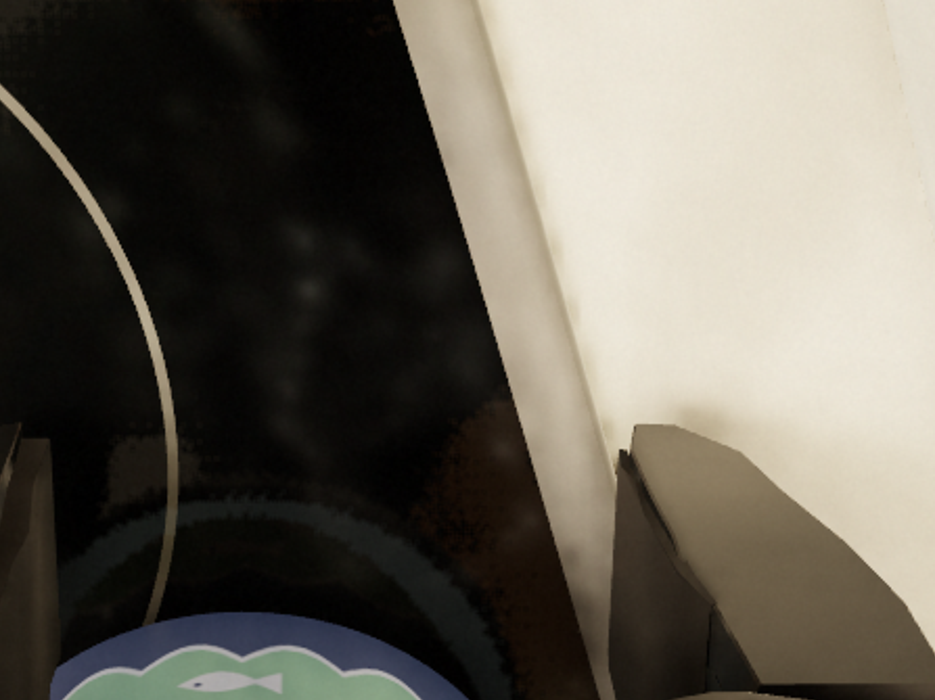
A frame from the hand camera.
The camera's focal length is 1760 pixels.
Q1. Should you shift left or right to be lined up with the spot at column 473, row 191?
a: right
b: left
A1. a

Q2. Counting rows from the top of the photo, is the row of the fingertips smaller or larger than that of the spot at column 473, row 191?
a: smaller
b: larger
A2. b

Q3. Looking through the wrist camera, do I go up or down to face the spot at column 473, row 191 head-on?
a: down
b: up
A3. b

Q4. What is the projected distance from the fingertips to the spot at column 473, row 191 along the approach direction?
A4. 8 millimeters

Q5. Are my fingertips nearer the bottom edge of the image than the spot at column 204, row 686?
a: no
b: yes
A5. a

